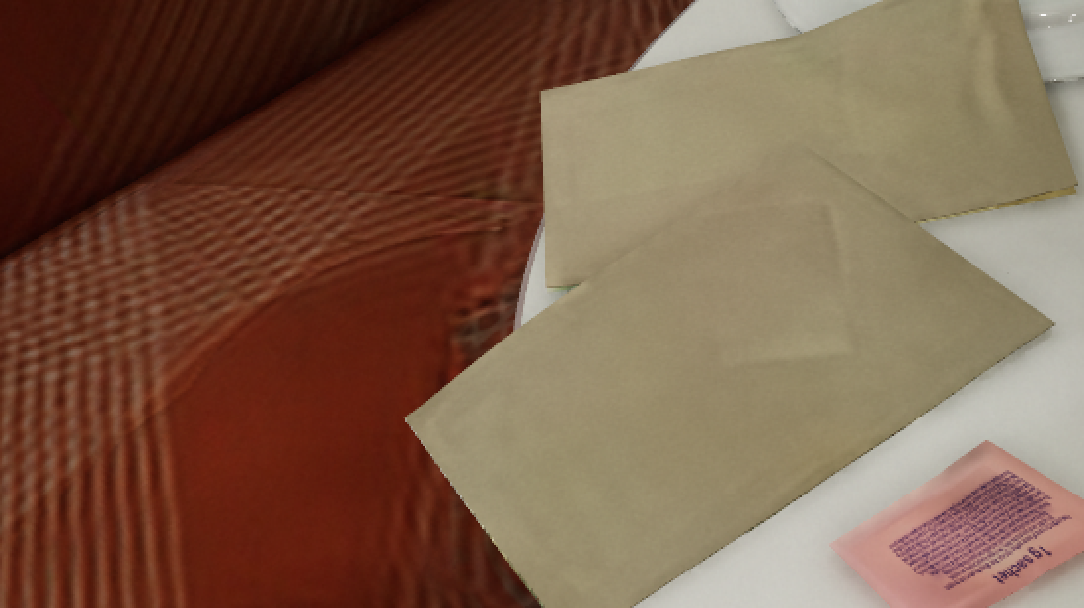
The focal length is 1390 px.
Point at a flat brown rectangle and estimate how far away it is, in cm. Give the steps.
Pixel: (913, 77)
Edges: (543, 174), (1042, 80)
Span in the image = √((1042 − 543)² + (174 − 80)²) = 508 px
Physical span ≈ 16.7 cm
Depth = focal length × physical span / span in the image = 1390 × 16.7 / 508 = 45.7 cm
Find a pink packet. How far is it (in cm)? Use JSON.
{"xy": [982, 563], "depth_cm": 34.4}
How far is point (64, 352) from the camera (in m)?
0.873
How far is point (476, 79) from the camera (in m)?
1.007
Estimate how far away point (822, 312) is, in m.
0.409
